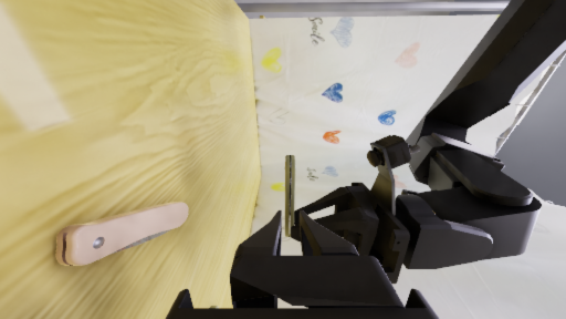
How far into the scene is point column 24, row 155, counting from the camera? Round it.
3 in.

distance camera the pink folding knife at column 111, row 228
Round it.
4 in.

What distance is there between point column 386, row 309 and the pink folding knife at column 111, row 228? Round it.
6 in.

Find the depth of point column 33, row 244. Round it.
3 in.

